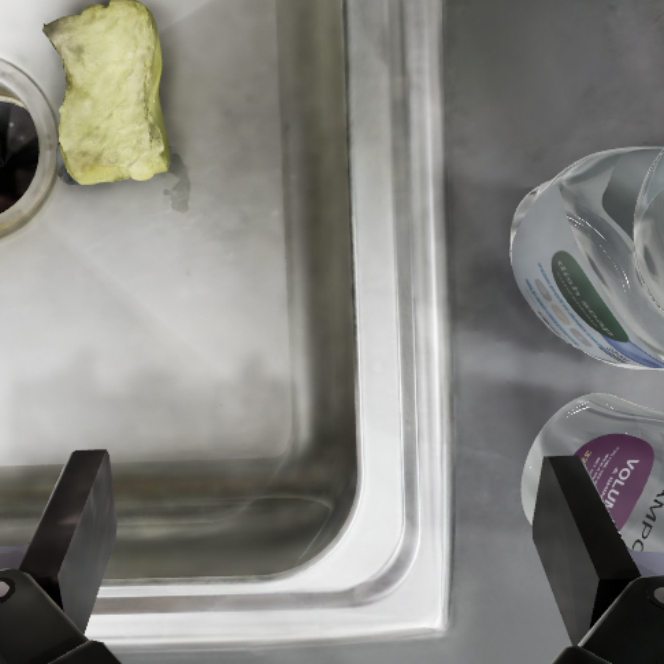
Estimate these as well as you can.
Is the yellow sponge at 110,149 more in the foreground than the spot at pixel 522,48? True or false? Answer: false
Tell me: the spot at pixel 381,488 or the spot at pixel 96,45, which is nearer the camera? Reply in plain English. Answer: The spot at pixel 381,488 is nearer the lens.
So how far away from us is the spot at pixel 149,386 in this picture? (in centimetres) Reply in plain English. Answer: Estimated at 53.0 cm.
